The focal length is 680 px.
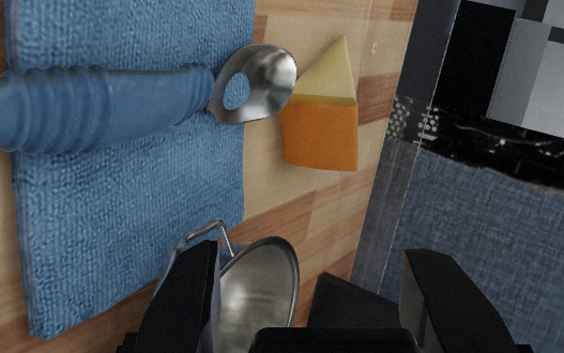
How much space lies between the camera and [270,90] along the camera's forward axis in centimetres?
25.6

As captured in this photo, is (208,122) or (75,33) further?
(208,122)

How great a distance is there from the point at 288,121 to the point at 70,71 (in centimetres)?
14.0

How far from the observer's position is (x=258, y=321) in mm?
301

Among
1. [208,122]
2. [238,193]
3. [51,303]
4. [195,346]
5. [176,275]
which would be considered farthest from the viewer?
[238,193]

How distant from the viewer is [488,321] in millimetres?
148

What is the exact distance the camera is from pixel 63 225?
188mm

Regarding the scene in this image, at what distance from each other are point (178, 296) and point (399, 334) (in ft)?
0.203

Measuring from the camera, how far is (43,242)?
18.4 cm

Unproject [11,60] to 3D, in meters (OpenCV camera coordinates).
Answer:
(-0.064, -0.027, 0.160)

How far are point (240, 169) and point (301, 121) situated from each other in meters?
0.040

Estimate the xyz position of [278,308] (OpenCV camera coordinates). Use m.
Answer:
(-0.001, 0.058, 0.299)

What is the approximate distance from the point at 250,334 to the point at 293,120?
9.6 centimetres

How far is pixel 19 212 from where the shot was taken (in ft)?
0.593

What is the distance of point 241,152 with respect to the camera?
0.857 ft

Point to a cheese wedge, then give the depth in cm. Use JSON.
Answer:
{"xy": [315, 129], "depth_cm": 29.0}

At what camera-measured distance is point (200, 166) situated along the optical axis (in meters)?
0.240

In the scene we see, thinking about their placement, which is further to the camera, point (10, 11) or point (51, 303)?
point (51, 303)

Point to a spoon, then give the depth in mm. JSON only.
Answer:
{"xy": [57, 124], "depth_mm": 159}
